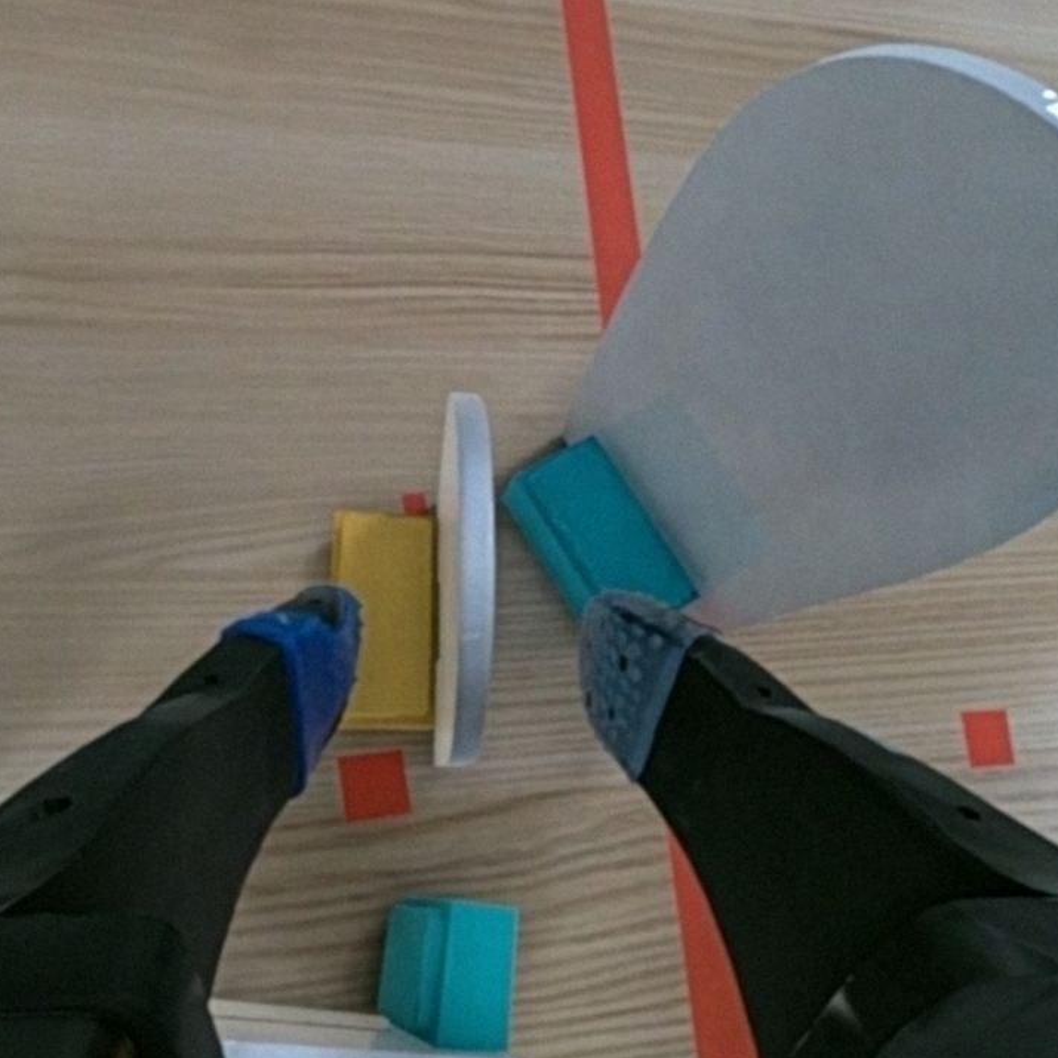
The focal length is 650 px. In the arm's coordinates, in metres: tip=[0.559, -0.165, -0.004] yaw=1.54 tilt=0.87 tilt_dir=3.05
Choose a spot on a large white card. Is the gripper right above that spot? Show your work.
Large white card: at (846, 402)
Spot straight below the gripper: (448, 630)
Error right in the picture ≈ 0.073 m
Error up in the picture ≈ 0.038 m
Picture right, in the arm's axes = (cos(yaw), sin(yaw)) = (cos(1.54), sin(1.54)) = (0.031, 1.000)
Picture up, in the arm's axes = (-sin(yaw), cos(yaw)) = (-1.000, 0.031)
Move = error right · picture right + error up · picture up = 0.073 · (0.031, 1.000) + 0.038 · (-1.000, 0.031) = (-0.036, 0.074) m
Target = tip + move = (0.559, -0.165) + (-0.036, 0.074) = (0.523, -0.091) m
Length of the move = √((-0.036)² + 0.074²) = 0.082 m
Lined up (within 0.02 m)? 0.082 ≥ 0.02, so no
